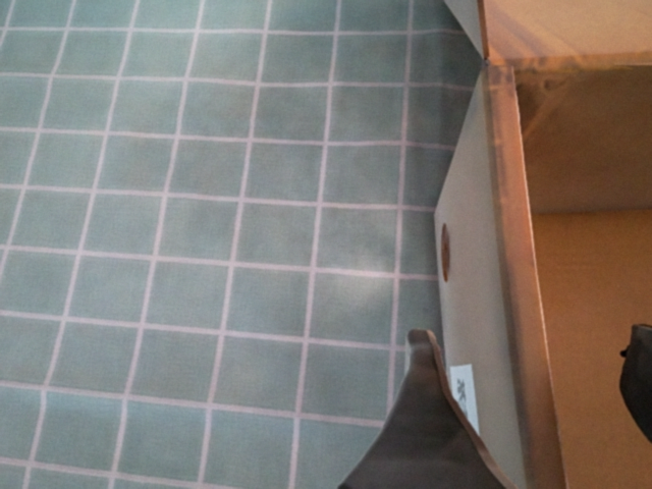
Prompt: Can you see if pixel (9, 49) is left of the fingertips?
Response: yes

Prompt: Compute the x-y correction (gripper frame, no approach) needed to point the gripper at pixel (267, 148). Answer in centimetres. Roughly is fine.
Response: 9 centimetres left, then 4 centimetres up

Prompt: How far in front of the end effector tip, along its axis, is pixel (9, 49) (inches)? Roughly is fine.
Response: approx. 9 inches

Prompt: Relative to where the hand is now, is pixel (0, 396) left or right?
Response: left

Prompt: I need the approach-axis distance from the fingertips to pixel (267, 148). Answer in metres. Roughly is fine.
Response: approx. 0.17 metres

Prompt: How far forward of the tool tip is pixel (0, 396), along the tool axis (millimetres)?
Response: approx. 98 millimetres

